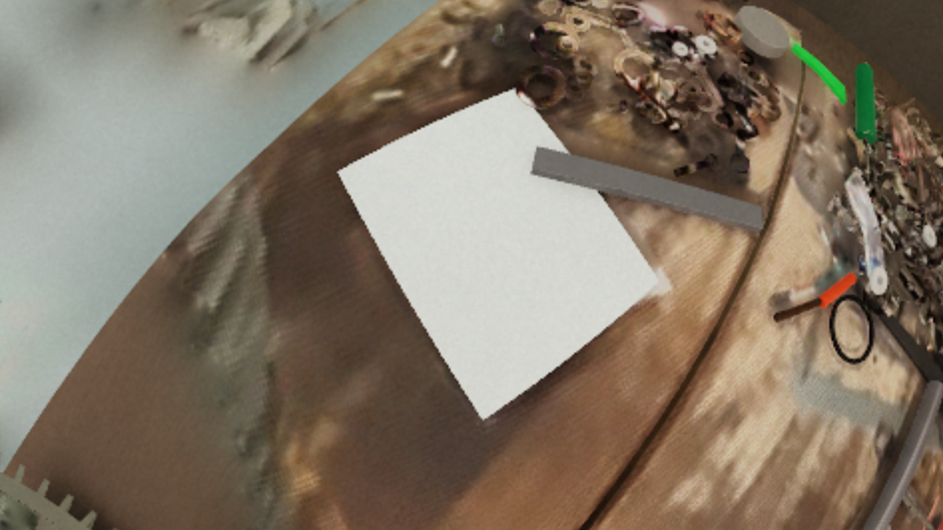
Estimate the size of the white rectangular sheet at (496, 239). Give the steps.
Physical size ≈ 18.2 cm
Edge pixels: (422, 127), (573, 354)
Size in pixels = √((573 − 422)² + (354 − 127)²) = 273 px
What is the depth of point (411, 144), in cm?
30.1
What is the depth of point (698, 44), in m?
0.347
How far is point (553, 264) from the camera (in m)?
0.272
